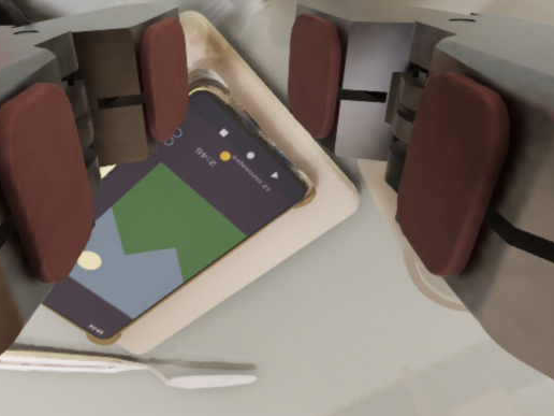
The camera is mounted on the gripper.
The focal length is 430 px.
What distance is point [18, 330] from the camera at, in metres? 0.059 meters
What distance is the white utensil @ [38, 357] from the camera at, in metres? 0.271 meters
What distance is point [321, 192] from the camera at, in metres? 0.216 meters
What distance is point [471, 231] from the camera at, in metres? 0.065 meters
What distance is point [381, 195] from the camera at, in metres? 0.172 meters
What distance is point [87, 324] from the camera at, in metres? 0.234 meters
